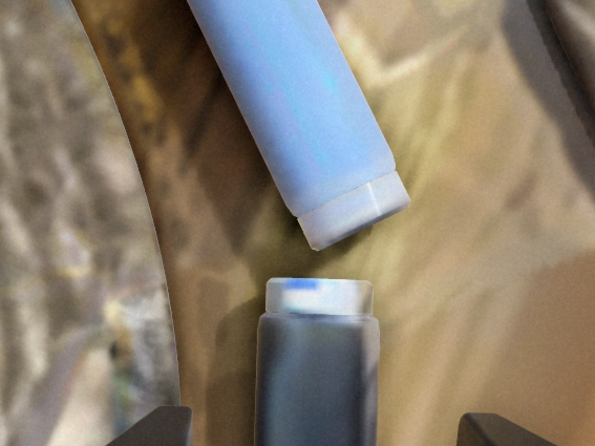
<question>Depth to the black thread spool at pixel (339, 338), please.</question>
<answer>approximately 11.9 cm</answer>
<question>Estimate depth: the light blue thread spool at pixel (302, 122).</question>
<answer>approximately 12.1 cm</answer>
<question>Tell me the distance from the camera to the spot at (110, 386).</question>
<answer>approximately 12.7 cm</answer>
<question>What depth does the camera see the spot at (396, 231) at?</question>
<answer>approximately 13.8 cm</answer>
<question>Depth to the spot at (181, 128), please.</question>
<answer>approximately 13.7 cm</answer>
<question>Camera distance of the spot at (505, 47)?</question>
<answer>approximately 14.1 cm</answer>
<question>How far do you reckon the light blue thread spool at pixel (302, 122) is from the black thread spool at pixel (339, 338)?</question>
<answer>approximately 2.9 cm</answer>
